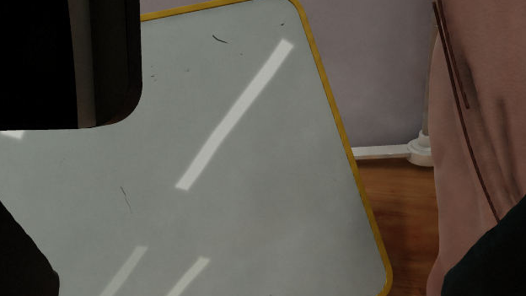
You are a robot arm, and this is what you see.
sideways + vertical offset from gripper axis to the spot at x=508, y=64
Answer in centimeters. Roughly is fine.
10 cm to the right, then 5 cm up.

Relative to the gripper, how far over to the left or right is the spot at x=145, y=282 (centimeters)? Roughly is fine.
7 cm to the left.

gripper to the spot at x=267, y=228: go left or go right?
Right.

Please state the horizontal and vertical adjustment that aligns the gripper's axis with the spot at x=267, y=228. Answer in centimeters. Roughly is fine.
2 cm to the right, then 6 cm down.

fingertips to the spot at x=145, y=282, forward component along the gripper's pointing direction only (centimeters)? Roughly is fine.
Approximately 21 cm.

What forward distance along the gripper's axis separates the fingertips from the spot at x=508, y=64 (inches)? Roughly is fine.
Approximately 3 in.

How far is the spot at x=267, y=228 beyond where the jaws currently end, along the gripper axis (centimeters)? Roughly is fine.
Approximately 24 cm.

